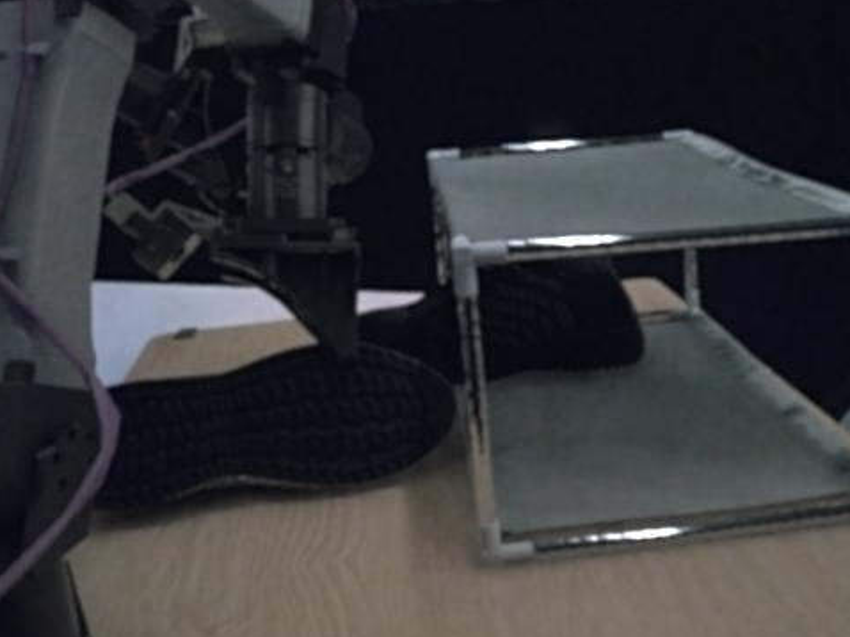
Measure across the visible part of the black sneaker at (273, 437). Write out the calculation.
Actual size ≈ 9.2 cm
Opposite edges: (264, 356), (279, 485)
Size in pixels = √((279 - 264)² + (485 - 356)²) = 130 px
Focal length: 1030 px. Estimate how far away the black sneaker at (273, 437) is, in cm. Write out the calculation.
Distance from the camera = focal length · actual size / size in pixels = 1030 · 9.2 / 130 = 72.9 cm
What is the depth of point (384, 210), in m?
2.074
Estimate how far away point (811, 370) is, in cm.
236.2
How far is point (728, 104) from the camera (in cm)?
216.9
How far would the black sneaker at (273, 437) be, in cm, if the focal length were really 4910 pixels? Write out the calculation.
Distance from the camera = focal length · actual size / size in pixels = 4910 · 9.2 / 130 = 347.5 cm
